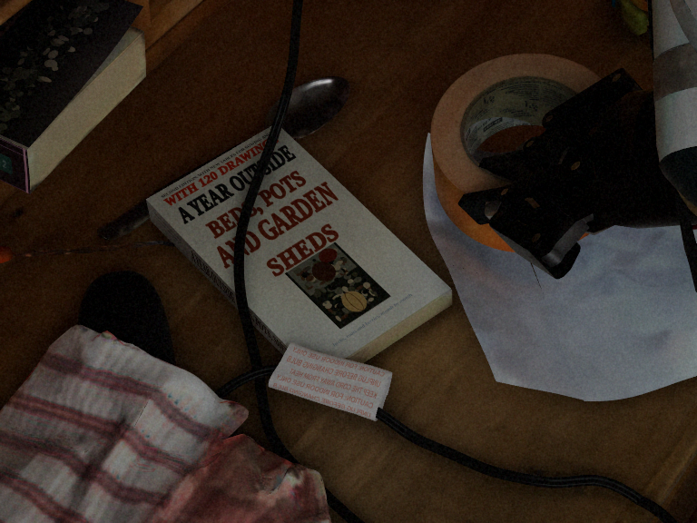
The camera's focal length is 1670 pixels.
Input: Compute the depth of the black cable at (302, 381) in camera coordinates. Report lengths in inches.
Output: 38.2 inches
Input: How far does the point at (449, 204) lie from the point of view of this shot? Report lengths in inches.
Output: 40.3 inches
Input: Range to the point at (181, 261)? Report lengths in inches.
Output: 41.7 inches
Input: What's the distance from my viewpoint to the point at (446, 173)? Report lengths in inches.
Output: 39.3 inches
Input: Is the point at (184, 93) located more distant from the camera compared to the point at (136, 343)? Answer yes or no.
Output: Yes
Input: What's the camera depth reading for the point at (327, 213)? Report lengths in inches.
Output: 41.4 inches
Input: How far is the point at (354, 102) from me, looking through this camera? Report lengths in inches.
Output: 45.4 inches
